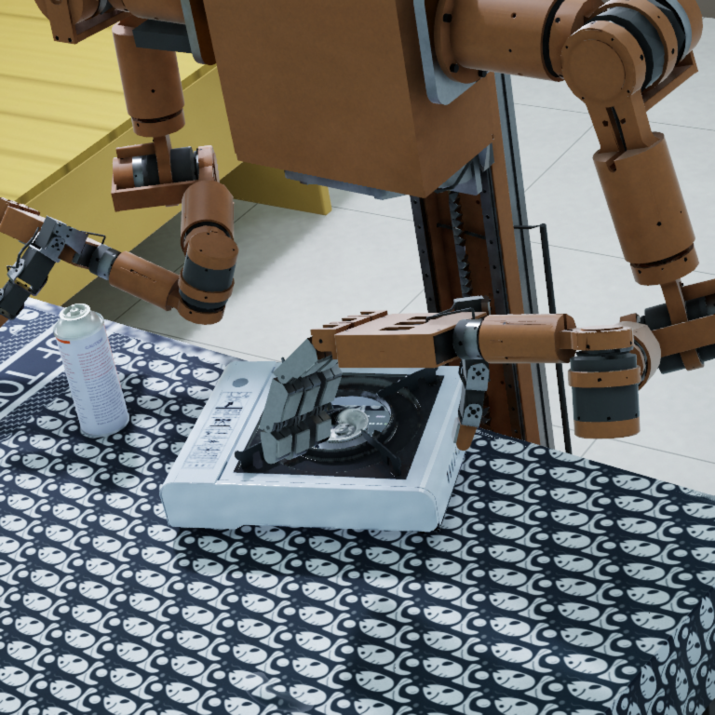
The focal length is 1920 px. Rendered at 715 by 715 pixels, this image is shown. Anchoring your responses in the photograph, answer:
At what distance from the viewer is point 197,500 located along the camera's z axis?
2.271m

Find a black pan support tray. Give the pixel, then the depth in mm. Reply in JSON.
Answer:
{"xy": [409, 426], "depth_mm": 2302}

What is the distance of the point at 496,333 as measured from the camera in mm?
1950

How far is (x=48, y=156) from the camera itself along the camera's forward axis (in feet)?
12.301

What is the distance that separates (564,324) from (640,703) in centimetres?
41.1

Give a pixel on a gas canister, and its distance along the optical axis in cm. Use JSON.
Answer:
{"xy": [84, 348], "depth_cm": 244.3}

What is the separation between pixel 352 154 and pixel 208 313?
31.7cm

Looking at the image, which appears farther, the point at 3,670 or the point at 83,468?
the point at 83,468

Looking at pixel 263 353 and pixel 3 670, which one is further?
pixel 263 353

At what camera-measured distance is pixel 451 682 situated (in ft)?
6.636

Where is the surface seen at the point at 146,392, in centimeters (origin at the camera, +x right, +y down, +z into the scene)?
(-28.5, 4.7, 259.1)

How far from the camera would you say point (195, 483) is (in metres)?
2.259

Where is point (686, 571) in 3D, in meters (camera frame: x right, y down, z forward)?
(0.363, 0.235, 2.114)

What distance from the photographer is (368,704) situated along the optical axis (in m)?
2.015

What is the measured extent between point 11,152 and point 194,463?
5.471ft

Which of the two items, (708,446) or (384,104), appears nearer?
(384,104)

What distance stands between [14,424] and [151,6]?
58.7 cm

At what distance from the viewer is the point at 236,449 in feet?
7.559

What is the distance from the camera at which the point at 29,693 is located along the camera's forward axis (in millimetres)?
2113

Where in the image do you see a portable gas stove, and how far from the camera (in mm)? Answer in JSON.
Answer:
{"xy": [211, 457], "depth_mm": 2294}
